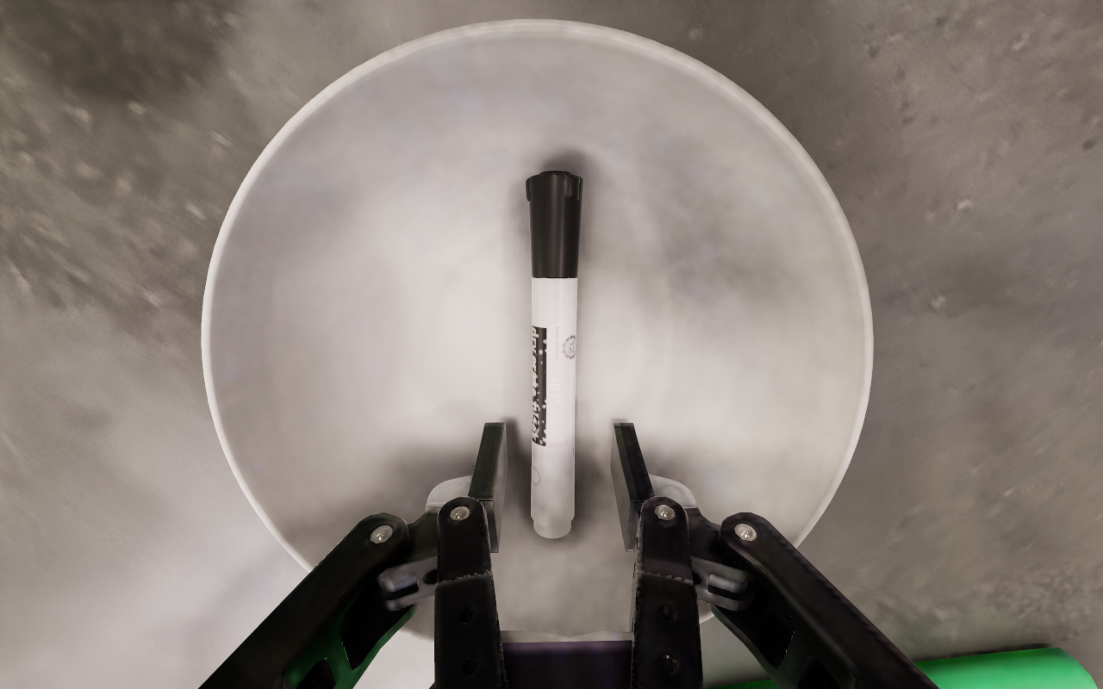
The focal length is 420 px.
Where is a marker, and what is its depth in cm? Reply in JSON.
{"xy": [548, 308], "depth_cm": 13.9}
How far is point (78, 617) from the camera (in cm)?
21.1
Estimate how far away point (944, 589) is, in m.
0.205
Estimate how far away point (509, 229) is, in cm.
15.7
